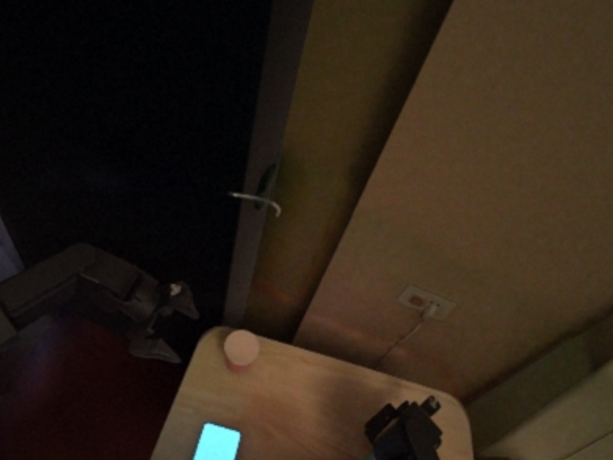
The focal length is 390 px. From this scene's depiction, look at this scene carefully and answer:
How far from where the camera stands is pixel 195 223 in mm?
851

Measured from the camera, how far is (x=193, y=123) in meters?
0.68

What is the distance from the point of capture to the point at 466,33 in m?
0.58

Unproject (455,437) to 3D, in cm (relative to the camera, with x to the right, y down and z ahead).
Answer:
(30.1, 42.5, 83.1)

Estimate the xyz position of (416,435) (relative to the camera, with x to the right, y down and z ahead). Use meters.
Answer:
(0.151, 0.289, 0.565)

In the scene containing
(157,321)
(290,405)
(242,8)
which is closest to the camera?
(242,8)

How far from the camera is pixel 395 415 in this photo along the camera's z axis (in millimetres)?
632

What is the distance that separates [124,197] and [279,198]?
380 mm

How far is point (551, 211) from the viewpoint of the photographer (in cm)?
71.8

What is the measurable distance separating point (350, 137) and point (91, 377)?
1.22 meters

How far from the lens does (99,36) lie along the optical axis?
0.62 meters

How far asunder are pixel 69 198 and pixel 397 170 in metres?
0.80

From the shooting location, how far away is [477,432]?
1.07 m

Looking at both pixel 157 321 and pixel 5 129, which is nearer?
pixel 5 129

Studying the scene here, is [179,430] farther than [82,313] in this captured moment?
No

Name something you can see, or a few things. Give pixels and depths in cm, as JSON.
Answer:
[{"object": "wall socket", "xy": [427, 303], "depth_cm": 96.2}]

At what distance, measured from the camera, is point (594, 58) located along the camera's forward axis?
557 mm

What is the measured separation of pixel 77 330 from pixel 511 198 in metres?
1.49
